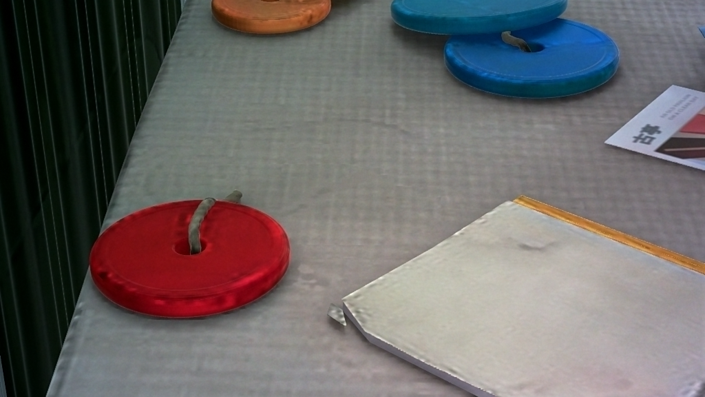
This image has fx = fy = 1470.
Query: Would you say the blue disc seen at [561, 57] sits under 200 centimetres away from the camera?
Result: yes
Query: Estimate depth: the postcard seen at [666, 132].
Result: ~84.3 centimetres
Query: What is the true 3D distance from the postcard seen at [666, 132] to the red disc seen at [150, 265]?
Result: ~31.7 centimetres
Query: the depth at the surface at [527, 253]?
Result: ~72.0 centimetres
Query: Would you say the surface at [549, 63] is behind the surface at [412, 338], depth-wise, from the camera's view?
Result: yes
Query: Are the camera and the red disc seen at [150, 265] separated by more than 100 centimetres?
Result: no
